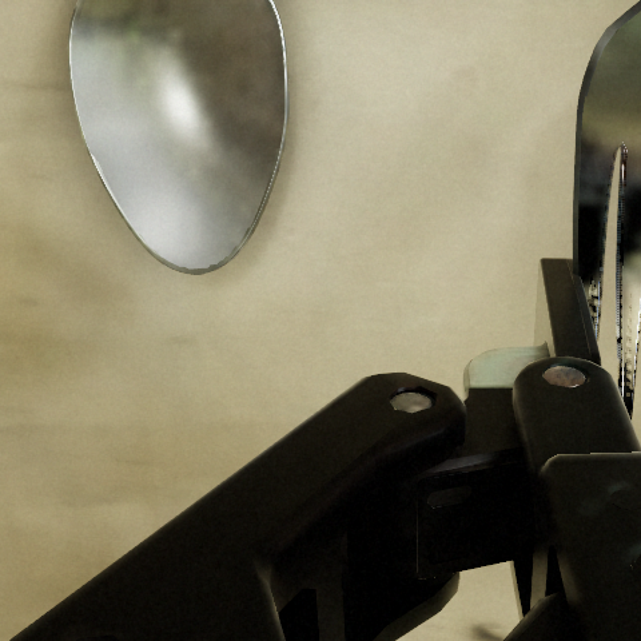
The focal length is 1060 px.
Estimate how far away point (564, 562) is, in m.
0.093
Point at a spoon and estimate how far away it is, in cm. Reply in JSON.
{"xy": [188, 104], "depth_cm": 20.5}
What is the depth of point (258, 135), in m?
0.202
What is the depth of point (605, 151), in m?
0.155
